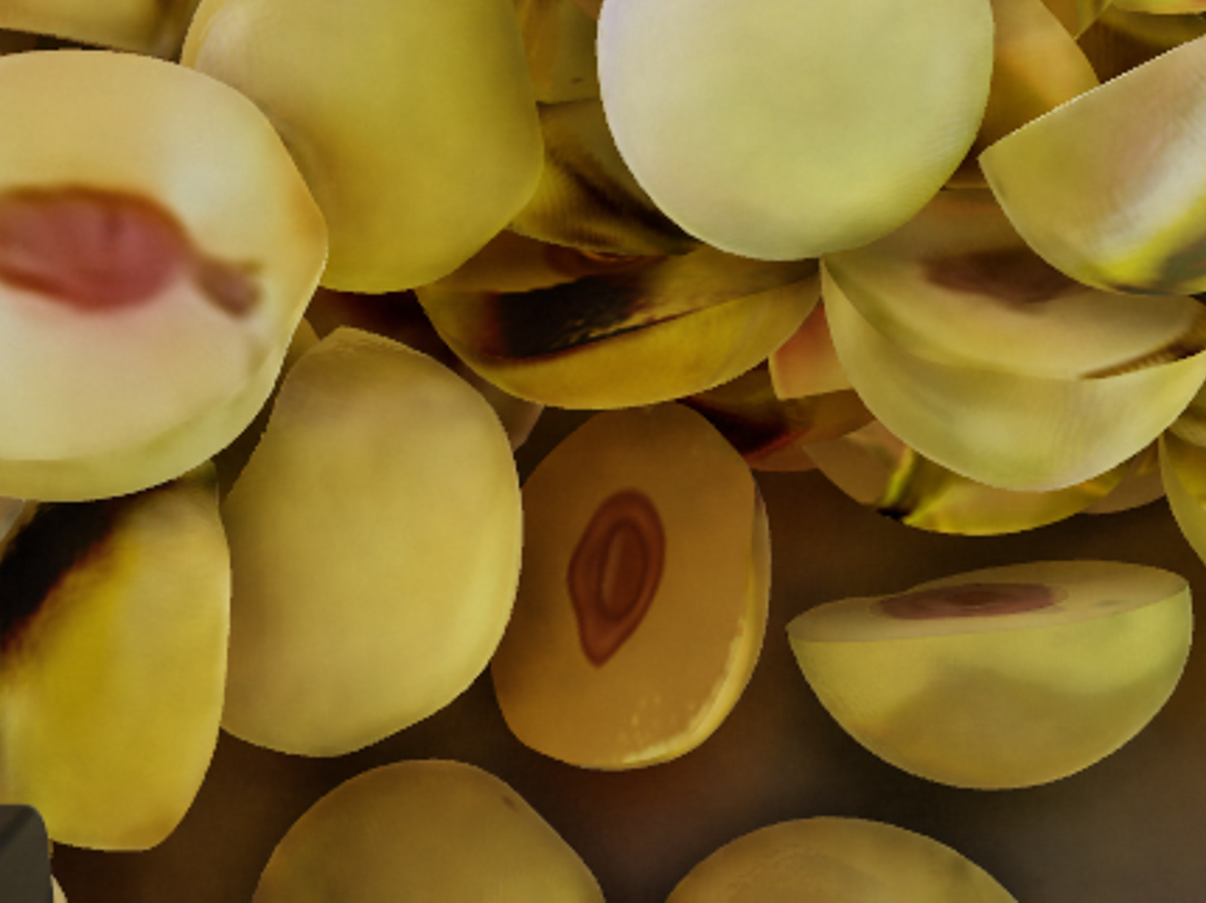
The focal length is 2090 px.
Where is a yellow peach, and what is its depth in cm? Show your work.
Pixel: (377, 534)
Endpoints: (370, 334), (370, 743)
Span in pixels = 743 − 334 = 409 px
True span ≈ 6.7 cm
Depth = focal length × true span / span in pixels = 2090 × 6.7 / 409 = 34.2 cm
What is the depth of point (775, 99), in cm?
30.3
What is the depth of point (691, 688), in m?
0.339
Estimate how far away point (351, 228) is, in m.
0.327
